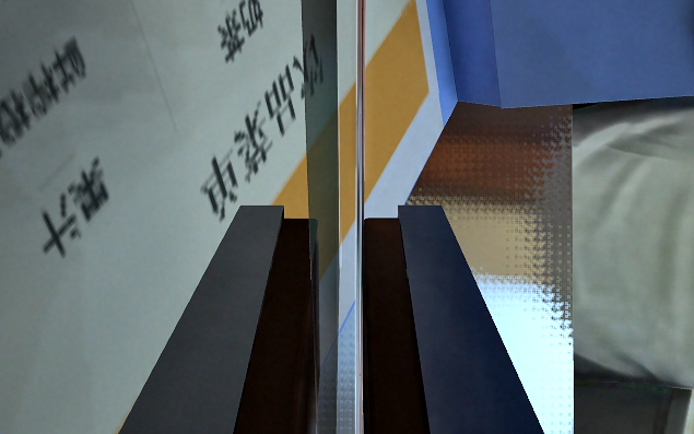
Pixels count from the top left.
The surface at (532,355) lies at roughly 55.1 cm from the camera.
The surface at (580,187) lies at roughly 132.4 cm from the camera.
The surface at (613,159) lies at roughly 130.2 cm from the camera.
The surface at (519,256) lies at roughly 49.7 cm from the camera.
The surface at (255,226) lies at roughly 7.8 cm from the camera.
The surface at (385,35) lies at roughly 29.0 cm from the camera.
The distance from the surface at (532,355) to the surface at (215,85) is 38.5 cm.
